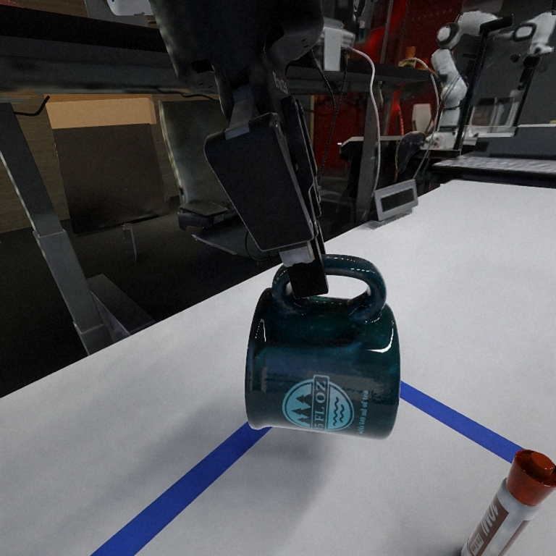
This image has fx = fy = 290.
[request] Find the distance between the spot at pixel x=435, y=376 and the camera.
[reply] 34.6cm
[request] quick check: the spot at pixel x=105, y=411 or the spot at pixel x=374, y=259 closer to cam?
[reply] The spot at pixel x=105, y=411
[request] Please compare the spot at pixel x=515, y=508 and the spot at pixel x=158, y=330 and say which is nearer to the camera.
[reply] The spot at pixel x=515, y=508
[request] Estimate the camera's range to the dark teal mug located at x=335, y=345.
[reply] 17.7cm
[request] How far away from the viewer does the marker located at x=495, y=520 sit?
[reply] 16.9cm
[request] Tell me how far it is between the marker located at x=495, y=520 and the dark teal mug located at x=335, y=345.
[reply] 13.4cm
